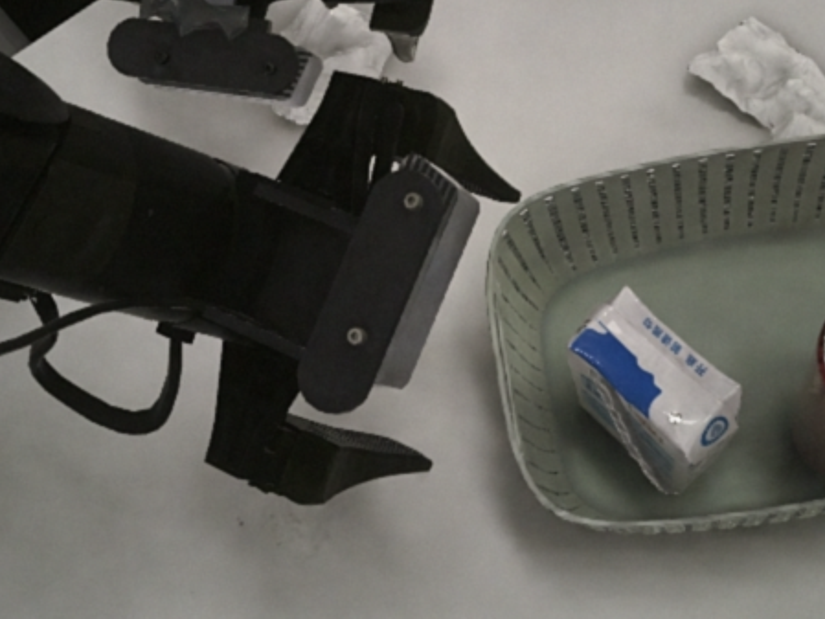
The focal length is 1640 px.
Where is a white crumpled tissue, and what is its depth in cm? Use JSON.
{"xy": [794, 76], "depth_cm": 78.8}
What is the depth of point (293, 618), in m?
0.757
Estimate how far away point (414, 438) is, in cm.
77.4
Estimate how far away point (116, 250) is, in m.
0.486
